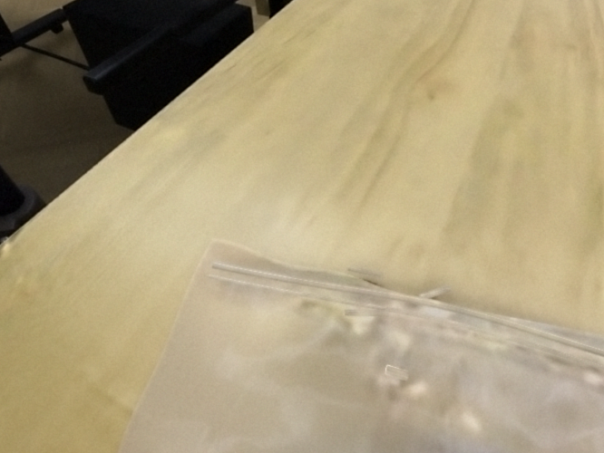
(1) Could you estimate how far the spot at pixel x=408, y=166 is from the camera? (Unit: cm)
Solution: 16.4
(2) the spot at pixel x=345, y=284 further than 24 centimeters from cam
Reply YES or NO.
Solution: NO
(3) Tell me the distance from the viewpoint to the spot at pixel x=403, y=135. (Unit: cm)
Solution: 17.6
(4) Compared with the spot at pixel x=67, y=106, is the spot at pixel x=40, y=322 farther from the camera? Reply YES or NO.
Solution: NO
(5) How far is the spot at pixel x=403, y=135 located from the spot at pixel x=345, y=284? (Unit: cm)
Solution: 8.4
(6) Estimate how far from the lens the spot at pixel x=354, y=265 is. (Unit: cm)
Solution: 13.6
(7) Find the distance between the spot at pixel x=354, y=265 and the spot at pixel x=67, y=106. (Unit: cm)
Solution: 147.0
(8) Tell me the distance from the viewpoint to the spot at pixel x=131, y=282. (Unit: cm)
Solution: 13.4
